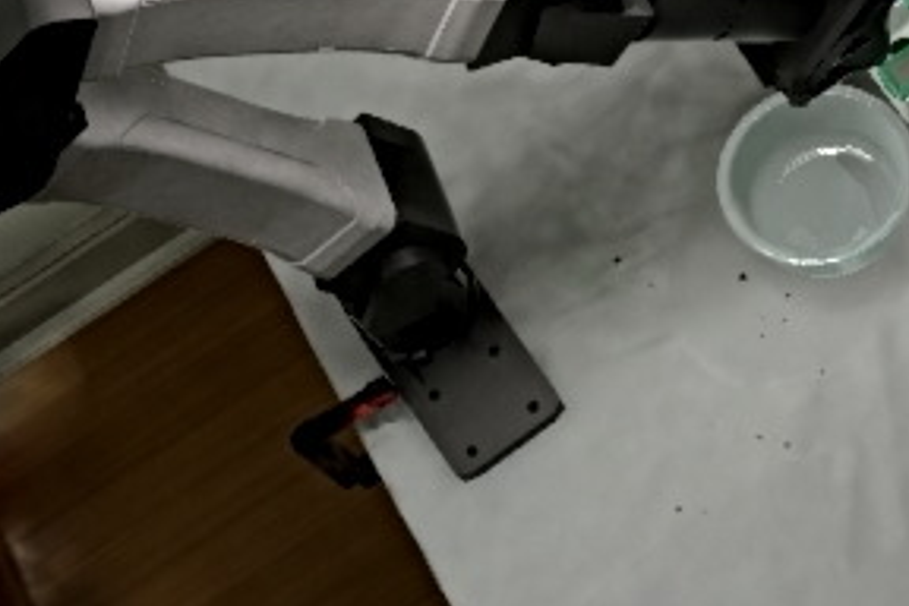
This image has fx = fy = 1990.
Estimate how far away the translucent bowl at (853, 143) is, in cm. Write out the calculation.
Real span ≈ 10.5 cm
Opposite edges: (732, 133), (905, 219)
Span in the image = √((905 − 732)² + (219 − 133)²) = 193 px
Depth = focal length × real span ÷ span in the image = 1990 × 10.5 ÷ 193 = 108.3 cm
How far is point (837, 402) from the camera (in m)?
1.029
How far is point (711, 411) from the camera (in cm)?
104.3
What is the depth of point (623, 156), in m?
1.118
